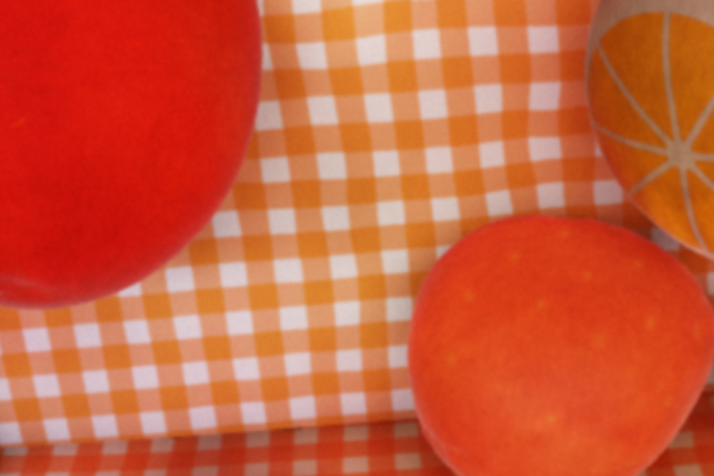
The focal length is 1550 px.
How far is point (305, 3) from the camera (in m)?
0.280
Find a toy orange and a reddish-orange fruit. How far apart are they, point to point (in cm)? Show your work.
Toy orange: at (702, 124), depth ≈ 24.0 cm
Reddish-orange fruit: at (521, 392), depth ≈ 26.5 cm
Gap in the image plane ≈ 4.6 cm
Depth gap = 26.5 − 24.0 = 2.5 cm
Distance = √(gap in the image plane² + depth gap²) = √(4.6² + 2.5²) = 5.2 cm
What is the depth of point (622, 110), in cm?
25.1
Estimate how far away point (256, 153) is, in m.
0.295
